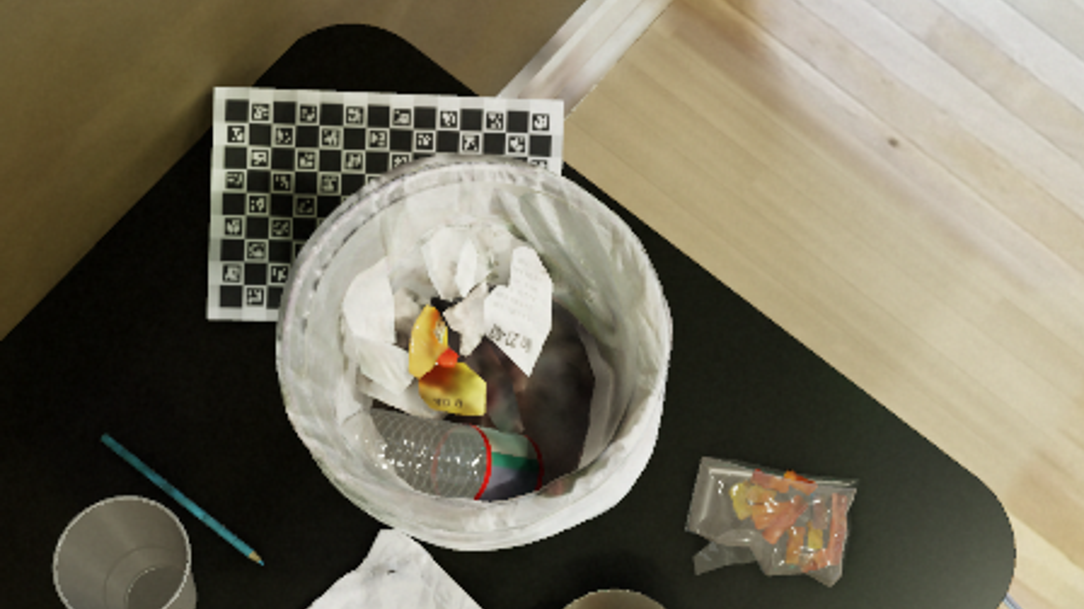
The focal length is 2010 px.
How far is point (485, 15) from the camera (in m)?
2.227
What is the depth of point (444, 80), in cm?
181.9
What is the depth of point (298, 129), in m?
1.726
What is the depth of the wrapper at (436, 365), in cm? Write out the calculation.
True size ≈ 7.6 cm
Opposite edges: (413, 331), (470, 415)
Size in the image = √((470 − 413)² + (415 − 331)²) = 102 px
Depth = focal length × true size / size in the image = 2010 × 7.6 / 102 = 149.8 cm
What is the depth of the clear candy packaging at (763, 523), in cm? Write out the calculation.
True size ≈ 13.8 cm
Opposite edges: (689, 513), (851, 536)
Size in the image = √((851 − 689)² + (536 − 513)²) = 164 px
Depth = focal length × true size / size in the image = 2010 × 13.8 / 164 = 169.1 cm
